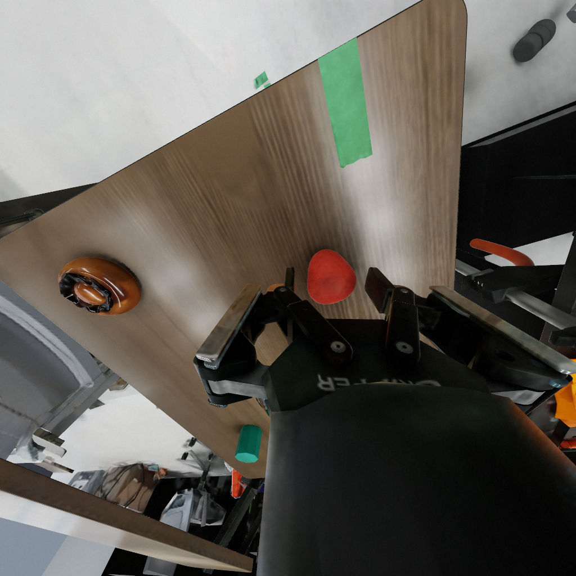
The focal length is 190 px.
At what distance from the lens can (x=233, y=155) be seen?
141 mm

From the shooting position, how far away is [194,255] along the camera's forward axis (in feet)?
0.598

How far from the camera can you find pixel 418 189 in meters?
0.146

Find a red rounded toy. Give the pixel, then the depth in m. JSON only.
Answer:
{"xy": [328, 285], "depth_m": 0.146}

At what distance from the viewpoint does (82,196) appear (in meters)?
0.161

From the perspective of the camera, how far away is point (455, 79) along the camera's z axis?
116mm

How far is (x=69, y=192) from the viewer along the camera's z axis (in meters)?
0.225

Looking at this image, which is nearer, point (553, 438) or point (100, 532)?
point (100, 532)

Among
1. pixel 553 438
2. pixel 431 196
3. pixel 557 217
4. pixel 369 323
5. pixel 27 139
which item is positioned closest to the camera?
pixel 369 323

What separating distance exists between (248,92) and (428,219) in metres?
0.814

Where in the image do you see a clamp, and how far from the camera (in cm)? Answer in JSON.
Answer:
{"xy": [512, 278], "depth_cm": 23.8}

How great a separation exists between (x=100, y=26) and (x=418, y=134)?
3.498 ft

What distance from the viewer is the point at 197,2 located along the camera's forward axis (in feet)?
1.805

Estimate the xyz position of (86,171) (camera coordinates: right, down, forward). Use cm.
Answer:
(-83.4, -48.1, 78.2)

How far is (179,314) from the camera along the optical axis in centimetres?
22.0

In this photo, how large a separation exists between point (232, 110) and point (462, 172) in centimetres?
83.1

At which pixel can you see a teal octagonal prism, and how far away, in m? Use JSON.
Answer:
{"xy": [246, 452], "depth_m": 0.303}

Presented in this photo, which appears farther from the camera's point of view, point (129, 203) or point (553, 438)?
point (553, 438)

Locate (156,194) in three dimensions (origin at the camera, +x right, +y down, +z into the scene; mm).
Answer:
(-109, -78, 157)

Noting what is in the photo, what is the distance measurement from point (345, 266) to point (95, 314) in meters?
0.291
